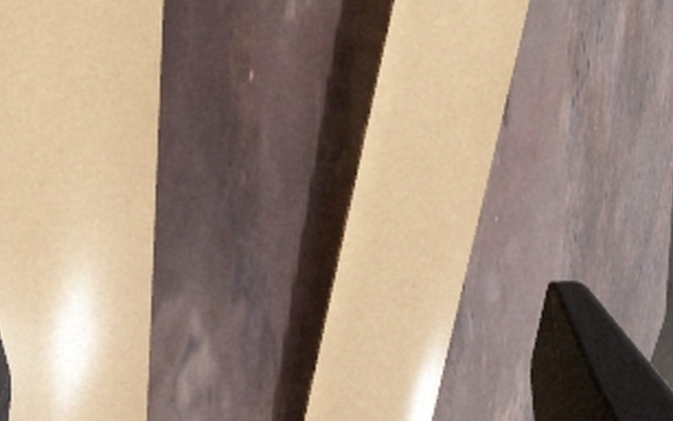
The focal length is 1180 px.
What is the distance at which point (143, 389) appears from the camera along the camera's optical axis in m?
0.27

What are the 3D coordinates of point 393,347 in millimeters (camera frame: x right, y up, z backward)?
(20, -47, -411)

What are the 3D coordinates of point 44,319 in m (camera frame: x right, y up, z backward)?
(-0.058, -0.022, -0.236)

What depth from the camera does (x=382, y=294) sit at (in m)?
0.39

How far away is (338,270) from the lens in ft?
1.13

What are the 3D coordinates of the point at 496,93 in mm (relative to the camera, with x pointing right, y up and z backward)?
(60, 44, -438)

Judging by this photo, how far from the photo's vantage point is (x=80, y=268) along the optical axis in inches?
9.55

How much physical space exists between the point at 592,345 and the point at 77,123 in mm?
155

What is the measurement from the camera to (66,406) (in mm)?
249

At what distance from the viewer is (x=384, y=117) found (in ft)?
1.17

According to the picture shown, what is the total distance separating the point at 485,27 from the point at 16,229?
9.45 inches

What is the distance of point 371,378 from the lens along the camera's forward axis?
1.311 ft

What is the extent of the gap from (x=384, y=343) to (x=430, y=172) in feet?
0.20

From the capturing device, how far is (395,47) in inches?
13.83

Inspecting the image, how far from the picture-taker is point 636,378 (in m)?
0.09

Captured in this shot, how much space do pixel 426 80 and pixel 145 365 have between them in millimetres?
157
